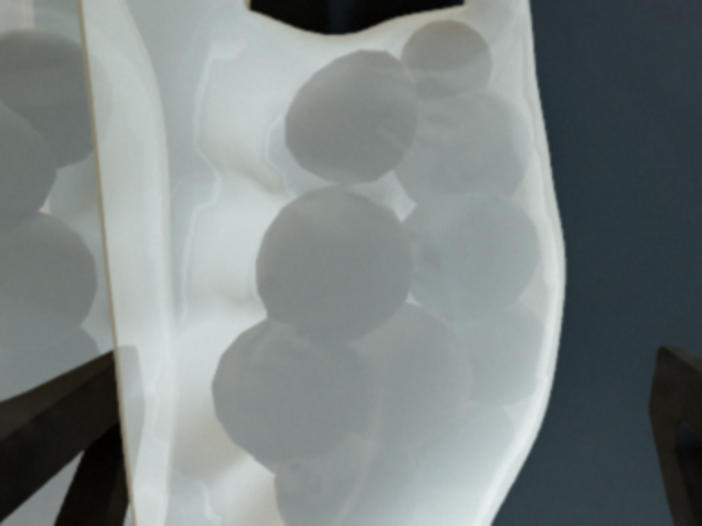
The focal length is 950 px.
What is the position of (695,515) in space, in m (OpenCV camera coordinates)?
(0.053, 0.039, 0.145)

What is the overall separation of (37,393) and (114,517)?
0.03 meters

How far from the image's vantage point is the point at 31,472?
4.71 inches

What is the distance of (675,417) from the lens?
152mm

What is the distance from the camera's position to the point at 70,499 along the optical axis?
0.489 feet

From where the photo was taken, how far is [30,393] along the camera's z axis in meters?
0.13

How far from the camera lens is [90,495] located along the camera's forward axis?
149mm

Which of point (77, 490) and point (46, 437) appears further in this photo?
point (77, 490)

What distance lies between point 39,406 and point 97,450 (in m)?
0.03

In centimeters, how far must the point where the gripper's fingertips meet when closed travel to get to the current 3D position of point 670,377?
4.6

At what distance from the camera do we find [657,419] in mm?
162

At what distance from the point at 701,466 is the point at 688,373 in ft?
0.05

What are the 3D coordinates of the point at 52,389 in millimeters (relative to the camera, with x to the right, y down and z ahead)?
(-42, 18, 134)

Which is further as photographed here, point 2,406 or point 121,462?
point 121,462

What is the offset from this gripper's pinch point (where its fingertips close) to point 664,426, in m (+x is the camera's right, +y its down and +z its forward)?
(0.044, 0.007, -0.008)

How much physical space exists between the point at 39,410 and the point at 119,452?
33 mm

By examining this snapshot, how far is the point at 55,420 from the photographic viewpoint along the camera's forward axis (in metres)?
0.13

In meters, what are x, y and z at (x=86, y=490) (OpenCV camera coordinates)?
(-0.041, 0.036, 0.150)

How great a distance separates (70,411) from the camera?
132mm

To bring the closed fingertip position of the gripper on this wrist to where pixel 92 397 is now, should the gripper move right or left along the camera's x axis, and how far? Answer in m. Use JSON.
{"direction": "left", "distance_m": 0.046}

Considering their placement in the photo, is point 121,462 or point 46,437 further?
point 121,462

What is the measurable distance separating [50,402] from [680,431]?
0.317ft

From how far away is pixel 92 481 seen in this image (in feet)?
0.50
